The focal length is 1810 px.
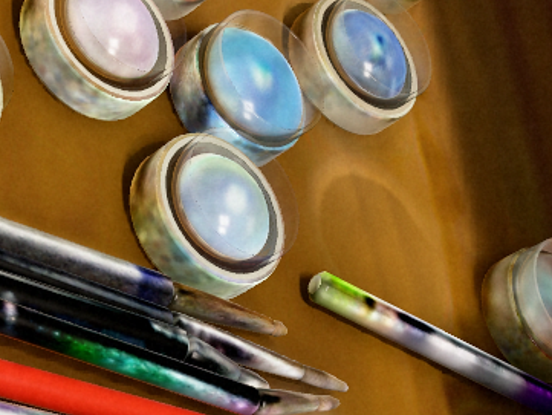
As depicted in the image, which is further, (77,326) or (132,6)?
(132,6)

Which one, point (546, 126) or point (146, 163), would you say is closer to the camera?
point (146, 163)

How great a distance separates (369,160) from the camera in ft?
1.615

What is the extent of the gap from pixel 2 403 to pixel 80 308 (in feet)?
0.106

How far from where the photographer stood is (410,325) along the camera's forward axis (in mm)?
459

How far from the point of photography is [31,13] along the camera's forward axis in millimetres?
419

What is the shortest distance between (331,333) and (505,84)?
0.445ft

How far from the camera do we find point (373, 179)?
0.490m

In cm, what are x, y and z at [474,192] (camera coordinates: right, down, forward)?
(5.7, -0.4, 51.9)

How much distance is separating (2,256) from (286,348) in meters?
0.088

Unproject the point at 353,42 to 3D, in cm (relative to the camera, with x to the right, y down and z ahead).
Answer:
(2.1, -4.4, 48.3)

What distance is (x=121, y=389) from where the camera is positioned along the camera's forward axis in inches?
15.62

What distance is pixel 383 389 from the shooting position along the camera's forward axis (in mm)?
455

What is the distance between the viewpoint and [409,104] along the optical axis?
0.495 meters

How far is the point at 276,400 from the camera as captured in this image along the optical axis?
16.24 inches

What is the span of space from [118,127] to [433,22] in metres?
0.144

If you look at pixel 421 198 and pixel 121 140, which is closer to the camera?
pixel 121 140

